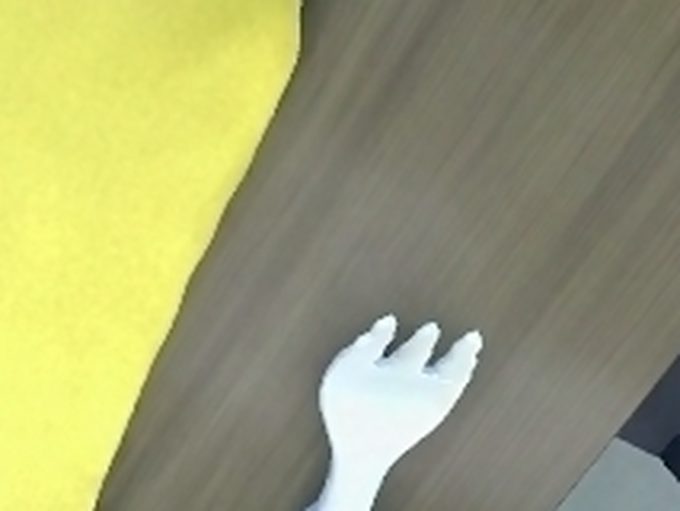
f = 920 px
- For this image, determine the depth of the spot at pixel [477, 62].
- About 140 millimetres.
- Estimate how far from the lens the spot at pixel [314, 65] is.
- About 136 millimetres.
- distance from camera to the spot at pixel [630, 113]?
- About 147 millimetres.
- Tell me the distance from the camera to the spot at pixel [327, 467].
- About 163 millimetres.
